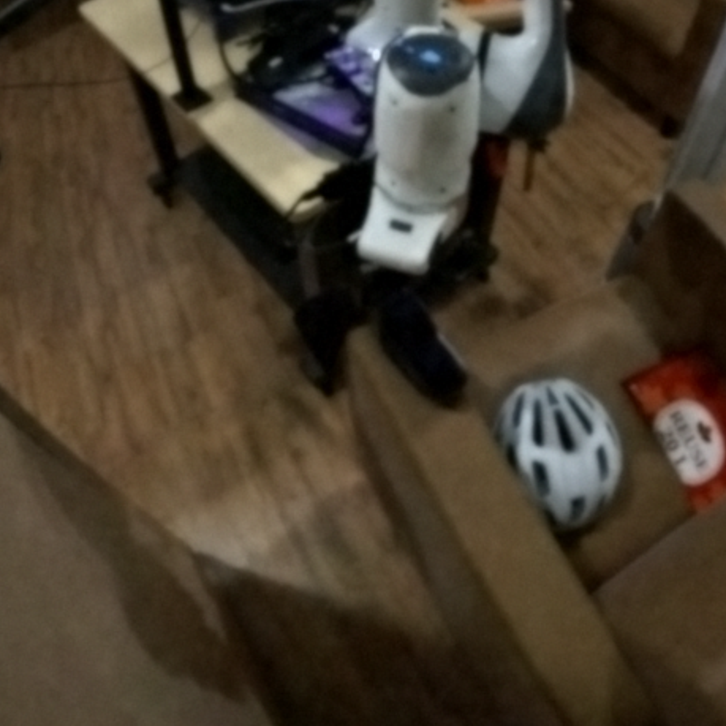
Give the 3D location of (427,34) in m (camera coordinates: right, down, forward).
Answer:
(0.046, -0.264, 0.425)

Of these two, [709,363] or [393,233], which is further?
[709,363]

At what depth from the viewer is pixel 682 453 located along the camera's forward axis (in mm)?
924

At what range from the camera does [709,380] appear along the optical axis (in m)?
0.980

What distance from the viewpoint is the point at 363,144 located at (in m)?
0.737

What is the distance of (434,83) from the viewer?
0.408 meters

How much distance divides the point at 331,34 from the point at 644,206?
3.071ft

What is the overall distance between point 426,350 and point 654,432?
52.0cm

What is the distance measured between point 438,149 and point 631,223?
1191mm

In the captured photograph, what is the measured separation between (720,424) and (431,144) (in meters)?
0.827

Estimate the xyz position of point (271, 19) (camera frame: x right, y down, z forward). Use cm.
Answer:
(-22.9, -78.5, 120.6)

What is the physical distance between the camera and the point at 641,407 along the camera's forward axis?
0.965m

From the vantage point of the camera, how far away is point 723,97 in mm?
953

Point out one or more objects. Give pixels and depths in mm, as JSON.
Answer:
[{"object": "red bag", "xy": [690, 415], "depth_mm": 950}, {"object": "golf club cover", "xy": [415, 361], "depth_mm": 697}]

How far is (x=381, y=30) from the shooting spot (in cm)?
87.9

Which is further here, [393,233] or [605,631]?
[605,631]

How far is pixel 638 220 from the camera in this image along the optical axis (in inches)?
55.67
